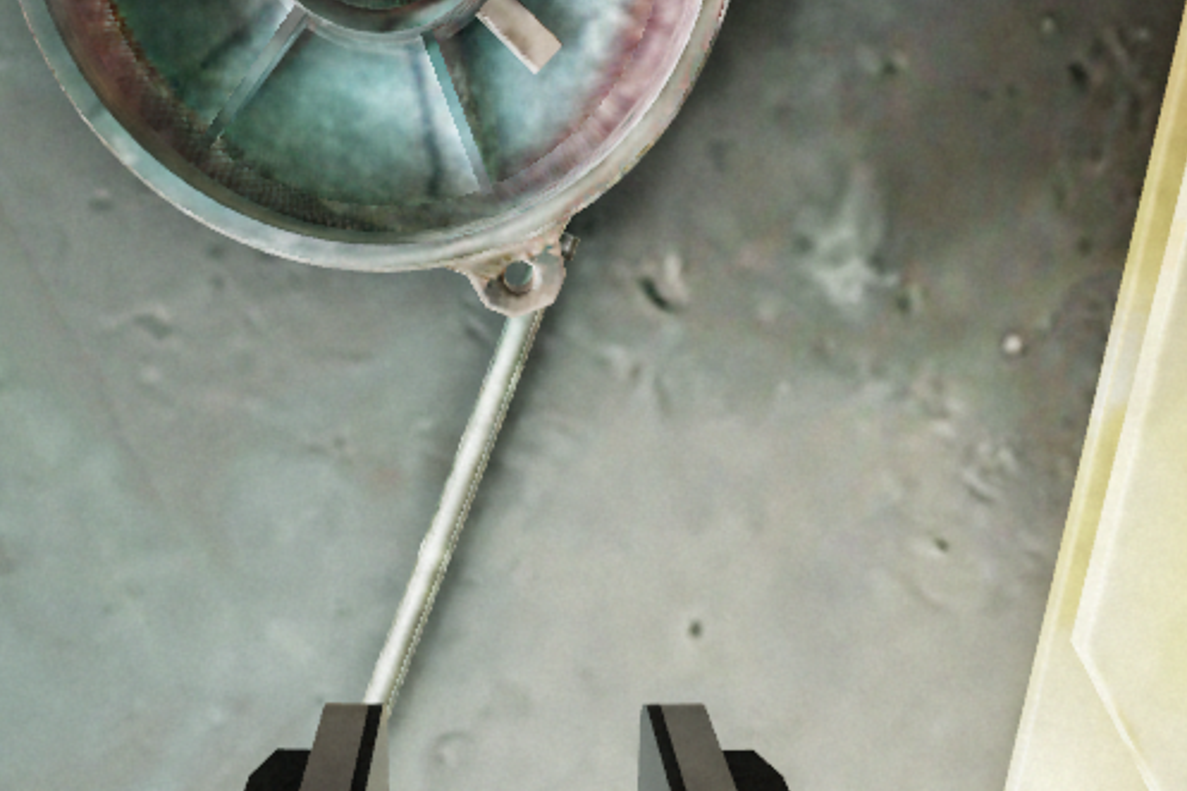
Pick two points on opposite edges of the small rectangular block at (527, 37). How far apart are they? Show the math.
Real size ≈ 1.4 cm
Opposite edges: (489, 0), (549, 59)
Size in pixels = √((549 − 489)² + (59 − 0)²) = 84 px
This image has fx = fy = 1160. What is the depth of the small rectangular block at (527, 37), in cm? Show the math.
Distance from the camera = focal length × real size ÷ size in pixels = 1160 × 1.4 ÷ 84 = 19.3 cm
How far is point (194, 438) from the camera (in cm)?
21.1
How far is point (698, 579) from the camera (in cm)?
22.0
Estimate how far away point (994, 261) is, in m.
0.212
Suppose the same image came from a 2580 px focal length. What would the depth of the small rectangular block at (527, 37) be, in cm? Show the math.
Distance from the camera = focal length × real size ÷ size in pixels = 2580 × 1.4 ÷ 84 = 43.0 cm
